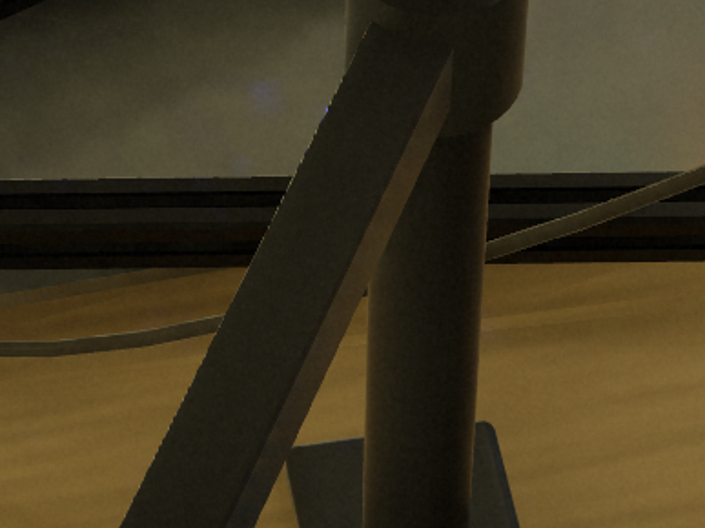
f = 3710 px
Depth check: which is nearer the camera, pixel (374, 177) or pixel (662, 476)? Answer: pixel (374, 177)
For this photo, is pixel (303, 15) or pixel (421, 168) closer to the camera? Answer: pixel (421, 168)
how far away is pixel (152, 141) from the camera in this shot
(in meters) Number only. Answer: 1.113
